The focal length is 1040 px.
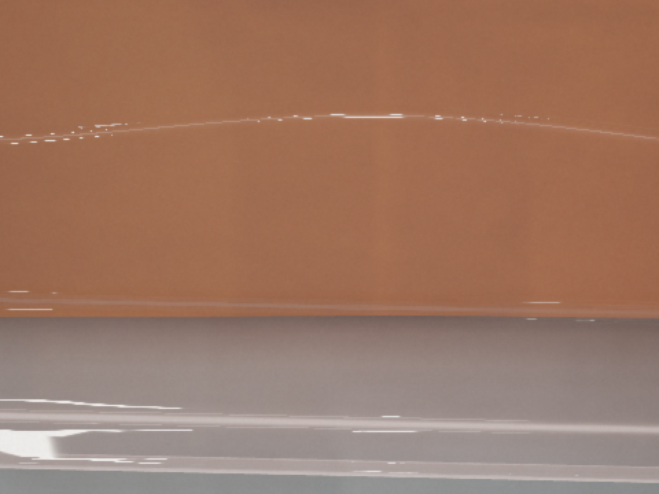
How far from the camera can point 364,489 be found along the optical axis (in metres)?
0.122

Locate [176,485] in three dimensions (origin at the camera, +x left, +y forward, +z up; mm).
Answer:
(18, 123, -28)

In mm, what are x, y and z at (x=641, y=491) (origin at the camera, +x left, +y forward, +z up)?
(-37, 121, -29)

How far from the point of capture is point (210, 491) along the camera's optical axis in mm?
123

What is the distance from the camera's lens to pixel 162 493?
0.404 ft

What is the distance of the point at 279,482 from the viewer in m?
0.123

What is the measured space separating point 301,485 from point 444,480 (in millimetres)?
17

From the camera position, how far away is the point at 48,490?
124mm

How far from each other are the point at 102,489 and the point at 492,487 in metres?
0.046

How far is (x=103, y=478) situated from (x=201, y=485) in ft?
0.038

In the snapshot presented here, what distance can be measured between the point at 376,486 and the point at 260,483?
14 mm

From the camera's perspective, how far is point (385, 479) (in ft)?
0.401

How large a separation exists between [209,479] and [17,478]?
0.075 feet

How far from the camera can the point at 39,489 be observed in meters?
0.124

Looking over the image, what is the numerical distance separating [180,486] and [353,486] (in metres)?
0.020

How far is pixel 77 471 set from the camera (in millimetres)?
124

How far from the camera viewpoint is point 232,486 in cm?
12.3

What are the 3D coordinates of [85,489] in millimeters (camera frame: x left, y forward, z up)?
(29, 124, -29)
